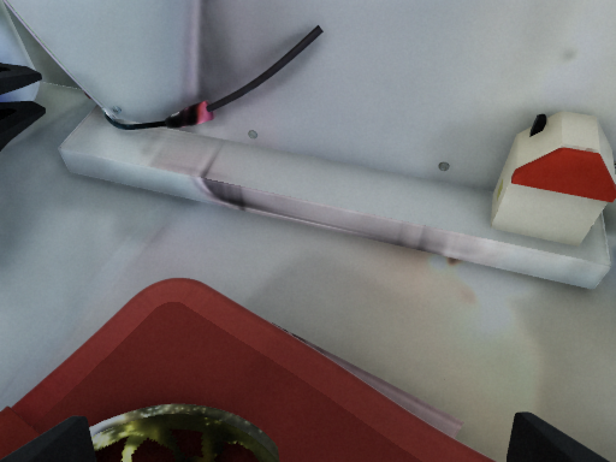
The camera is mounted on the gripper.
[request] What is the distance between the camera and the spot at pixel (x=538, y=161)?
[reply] 20.4 cm
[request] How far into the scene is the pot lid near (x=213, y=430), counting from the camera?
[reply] 13.5 cm
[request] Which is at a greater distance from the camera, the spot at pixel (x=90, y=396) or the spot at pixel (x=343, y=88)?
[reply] the spot at pixel (x=343, y=88)
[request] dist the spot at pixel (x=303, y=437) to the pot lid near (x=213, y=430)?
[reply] 2.5 cm
